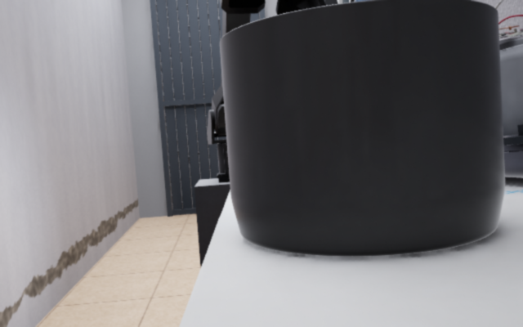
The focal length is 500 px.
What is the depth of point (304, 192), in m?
0.304
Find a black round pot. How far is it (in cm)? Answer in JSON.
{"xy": [408, 139], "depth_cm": 28.9}
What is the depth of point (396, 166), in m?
0.290
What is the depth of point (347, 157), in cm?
29.3
